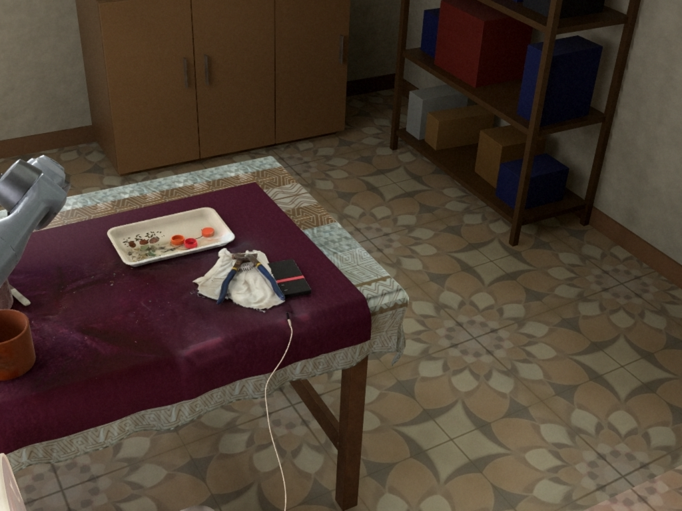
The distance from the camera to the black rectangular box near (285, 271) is 6.8 ft.
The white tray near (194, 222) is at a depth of 7.4 ft.
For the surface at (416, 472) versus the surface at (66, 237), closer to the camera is the surface at (66, 237).
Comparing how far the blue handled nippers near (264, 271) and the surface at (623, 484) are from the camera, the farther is the surface at (623, 484).
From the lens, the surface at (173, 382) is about 6.0 ft away.
